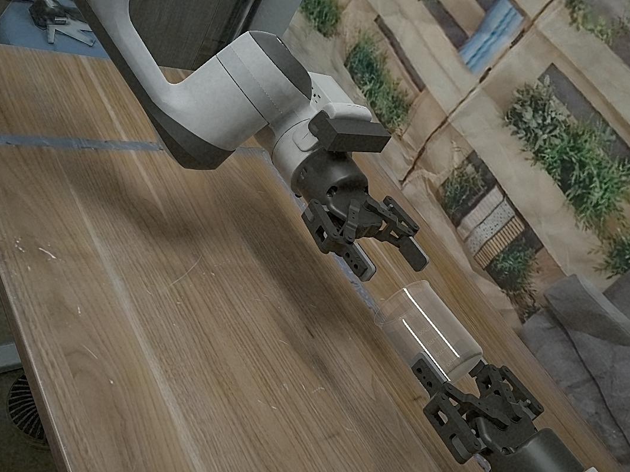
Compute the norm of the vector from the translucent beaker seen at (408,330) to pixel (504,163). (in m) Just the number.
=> 0.509
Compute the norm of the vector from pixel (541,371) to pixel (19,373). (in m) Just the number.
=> 1.206
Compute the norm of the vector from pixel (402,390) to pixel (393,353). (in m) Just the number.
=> 0.060
